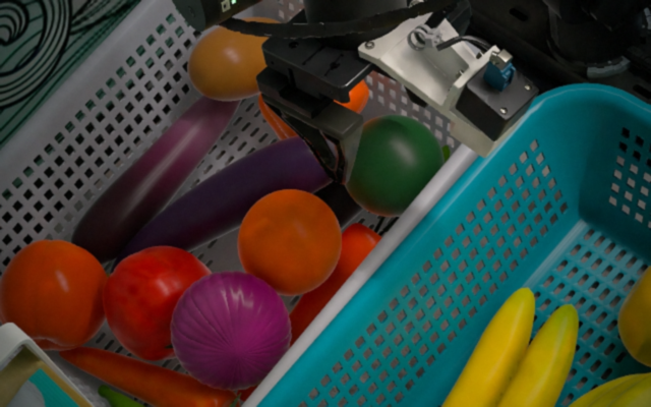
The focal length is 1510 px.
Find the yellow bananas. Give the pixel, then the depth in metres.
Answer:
(483, 378), 0.938 metres

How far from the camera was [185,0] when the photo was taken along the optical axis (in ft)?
2.535

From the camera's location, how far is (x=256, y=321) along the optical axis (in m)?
0.932

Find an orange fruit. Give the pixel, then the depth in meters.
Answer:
[291,241], 0.948 meters

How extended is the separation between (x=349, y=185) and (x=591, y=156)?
0.157 metres

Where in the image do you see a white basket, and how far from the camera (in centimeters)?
[114,57], 103.4 centimeters

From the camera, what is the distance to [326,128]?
2.753ft

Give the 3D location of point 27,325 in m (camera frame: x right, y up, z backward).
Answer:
(-0.195, -0.079, -0.985)

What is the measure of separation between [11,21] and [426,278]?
37.2cm

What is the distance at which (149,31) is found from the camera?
1.046m

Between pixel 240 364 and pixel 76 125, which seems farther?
pixel 76 125

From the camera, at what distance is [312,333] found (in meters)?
0.895

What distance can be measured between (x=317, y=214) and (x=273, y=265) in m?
0.044

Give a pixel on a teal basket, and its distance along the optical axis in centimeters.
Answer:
[578, 138], 96.1 centimeters

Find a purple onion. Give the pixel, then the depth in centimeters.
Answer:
(217,320), 92.6 centimeters

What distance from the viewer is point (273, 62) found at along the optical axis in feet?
2.794

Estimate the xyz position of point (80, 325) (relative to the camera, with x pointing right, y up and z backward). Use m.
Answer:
(-0.161, -0.080, -0.993)

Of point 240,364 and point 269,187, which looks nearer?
point 240,364

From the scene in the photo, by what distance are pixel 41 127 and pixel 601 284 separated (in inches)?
15.23

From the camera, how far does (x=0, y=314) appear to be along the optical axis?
1002mm

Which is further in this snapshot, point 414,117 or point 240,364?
point 414,117

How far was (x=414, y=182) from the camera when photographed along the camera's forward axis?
0.960m
